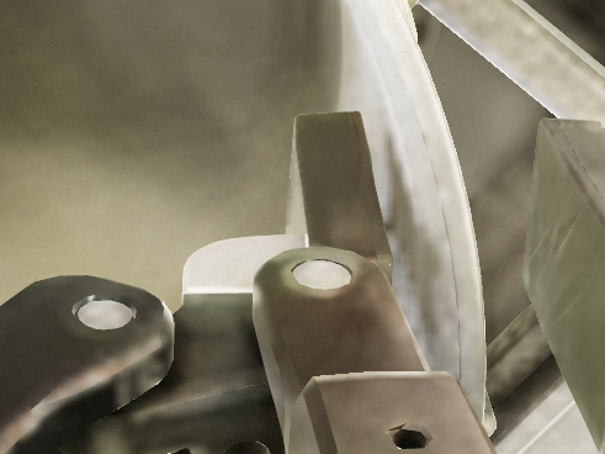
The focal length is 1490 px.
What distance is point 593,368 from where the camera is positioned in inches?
5.81

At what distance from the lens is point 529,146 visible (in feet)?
1.01

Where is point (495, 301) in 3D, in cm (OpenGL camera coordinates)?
(4.2, -1.6, -32.2)

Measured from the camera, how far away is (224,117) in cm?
24.7

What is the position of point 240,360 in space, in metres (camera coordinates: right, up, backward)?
(-0.005, -0.011, -0.122)

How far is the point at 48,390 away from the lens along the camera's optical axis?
10.8 cm

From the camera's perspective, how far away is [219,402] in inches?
4.69

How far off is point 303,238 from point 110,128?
0.11 m

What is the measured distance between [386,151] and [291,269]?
49mm

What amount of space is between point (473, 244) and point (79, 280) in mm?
34

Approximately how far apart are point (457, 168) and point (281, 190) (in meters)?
0.12

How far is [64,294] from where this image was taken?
0.12 metres

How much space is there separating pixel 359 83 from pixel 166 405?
0.09m

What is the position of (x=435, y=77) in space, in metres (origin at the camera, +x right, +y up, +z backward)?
(0.027, 0.030, -0.301)

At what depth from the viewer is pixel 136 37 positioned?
24.2cm

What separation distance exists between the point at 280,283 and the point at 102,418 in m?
0.02

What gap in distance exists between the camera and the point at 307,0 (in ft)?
0.77

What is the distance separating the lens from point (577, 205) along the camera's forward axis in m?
0.15
